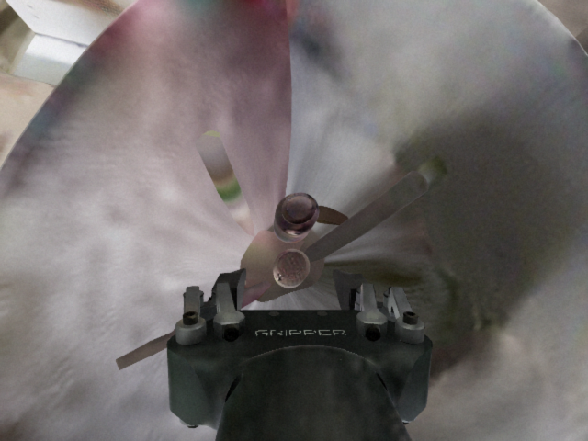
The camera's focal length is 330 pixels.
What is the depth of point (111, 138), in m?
0.176
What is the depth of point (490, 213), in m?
0.217
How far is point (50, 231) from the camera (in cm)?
15.9
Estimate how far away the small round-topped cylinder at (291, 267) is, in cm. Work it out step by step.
Actual size: about 2.6 cm
Opposite edges: (291, 249), (291, 287)
Size in pixels = 287 - 249 = 38 px
Distance = focal length * actual size / size in pixels = 330 * 2.6 / 38 = 22.6 cm
